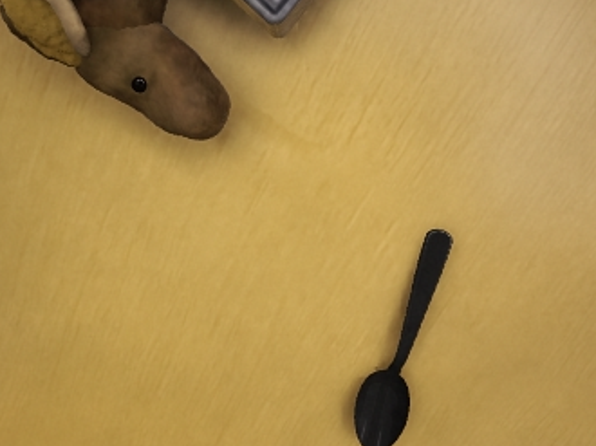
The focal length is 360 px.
> Estimate the true distance between the spot at pixel x=188, y=195 and the black spoon at x=381, y=432. I need it in cm. Digits only.
19.9
> Compute the norm of the vector from the spot at pixel x=586, y=210 to the spot at pixel x=103, y=112. I need it in cm. Digits only.
28.1
> Which one is less deep in the scene, the black spoon at x=381, y=432 or the spot at pixel x=288, y=154?
spot at pixel x=288, y=154
> Find the depth of the spot at pixel x=586, y=210. I need it in cm. Digits only.
20.8
> How long would a straight line from the spot at pixel x=288, y=154 to the spot at pixel x=423, y=65 be, in cm? Digits only.
8.6
> What is the depth value of the spot at pixel x=257, y=224, in cm? Digits only.
21.6
> how far away is the spot at pixel x=103, y=112 from the camera in this shot
I need it in cm. Digits only.
20.3
> depth of the spot at pixel x=360, y=91
I need it in cm. Digits only.
19.5
